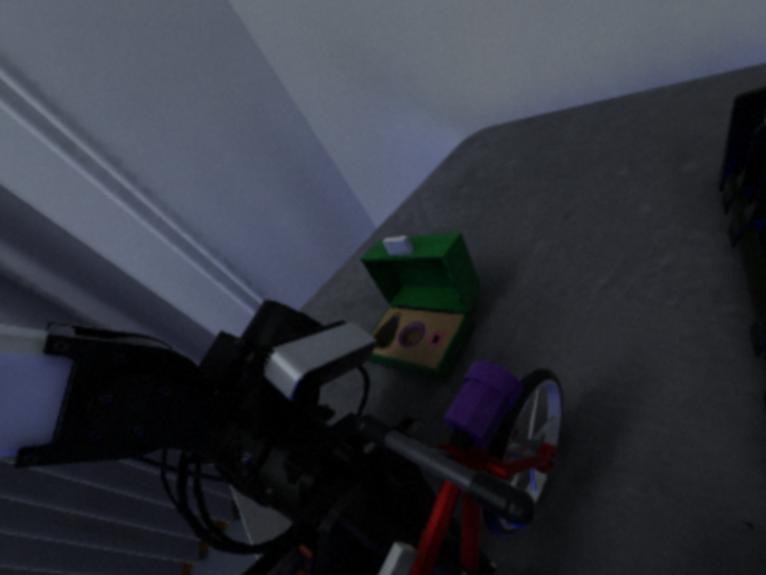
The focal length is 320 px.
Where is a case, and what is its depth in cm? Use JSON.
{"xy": [416, 273], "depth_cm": 38.5}
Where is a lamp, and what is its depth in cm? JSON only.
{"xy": [485, 418], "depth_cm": 12.9}
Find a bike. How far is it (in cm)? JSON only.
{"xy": [408, 566], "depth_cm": 11.6}
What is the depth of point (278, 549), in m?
0.16
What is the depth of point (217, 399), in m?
0.19
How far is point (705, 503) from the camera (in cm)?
18.3
